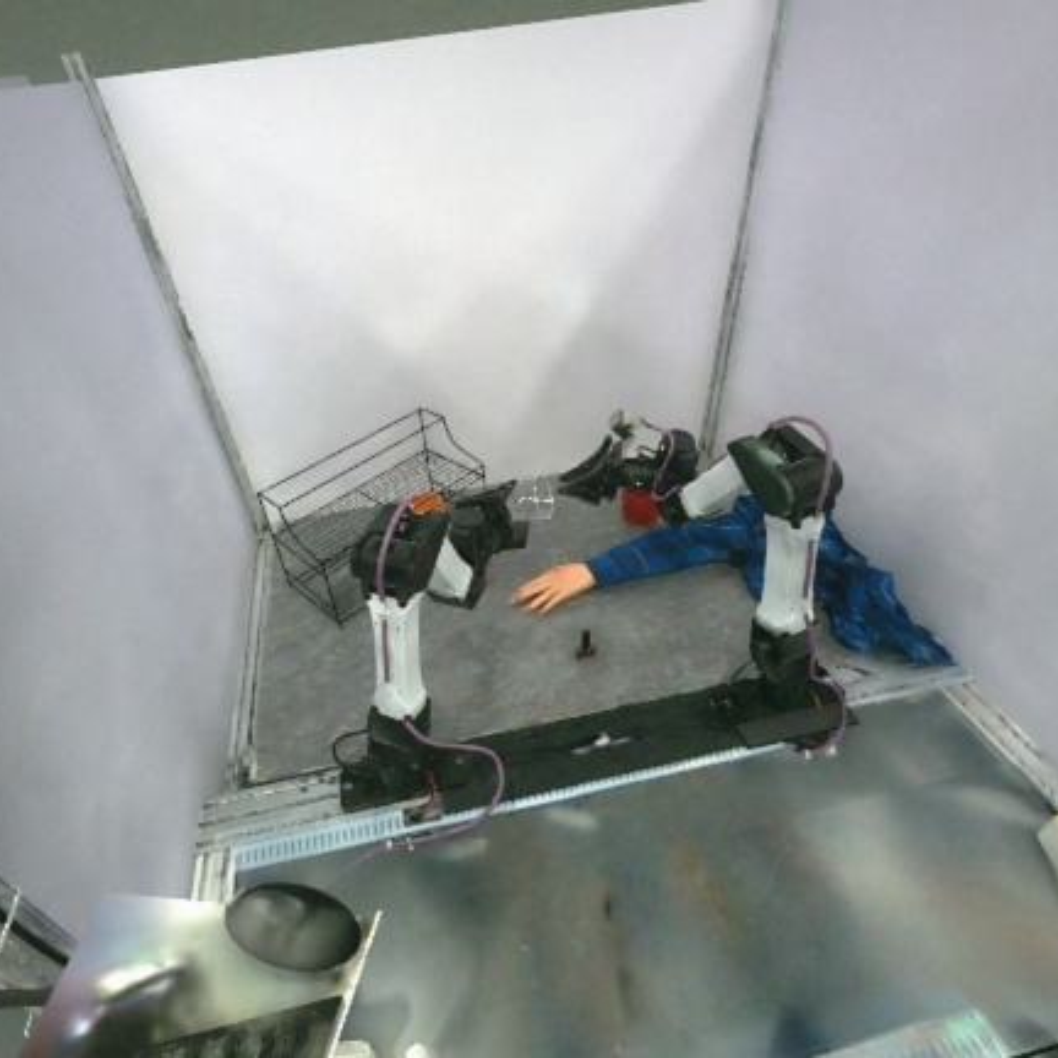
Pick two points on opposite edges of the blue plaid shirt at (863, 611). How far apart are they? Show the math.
Physical size ≈ 12.7 cm
Edges: (830, 636), (893, 591)
Apparent size = √((893 − 830)² + (636 − 591)²) = 77 px
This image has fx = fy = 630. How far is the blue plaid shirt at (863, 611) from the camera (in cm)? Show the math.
Depth = focal length × physical size / apparent size = 630 × 12.7 / 77 = 103.9 cm
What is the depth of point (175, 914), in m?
0.505
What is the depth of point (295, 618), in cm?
129.3
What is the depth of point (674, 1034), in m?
0.703
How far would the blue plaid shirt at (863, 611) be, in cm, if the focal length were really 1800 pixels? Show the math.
Depth = focal length × physical size / apparent size = 1800 × 12.7 / 77 = 296.9 cm
